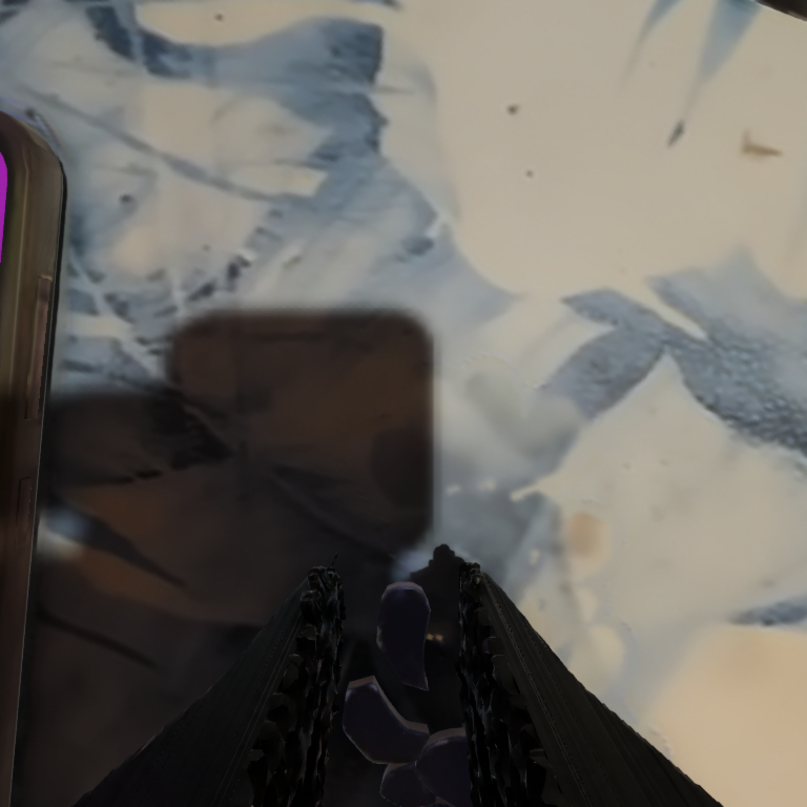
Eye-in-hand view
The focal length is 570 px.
In the gripper frame, the vertical correction needed to align with the spot at (12, 426) is 1 in up.
The spot at (35, 484) sits 3 in from the gripper's fingertips.
Right now, the spot at (25, 459) is 3 in from the gripper tips.
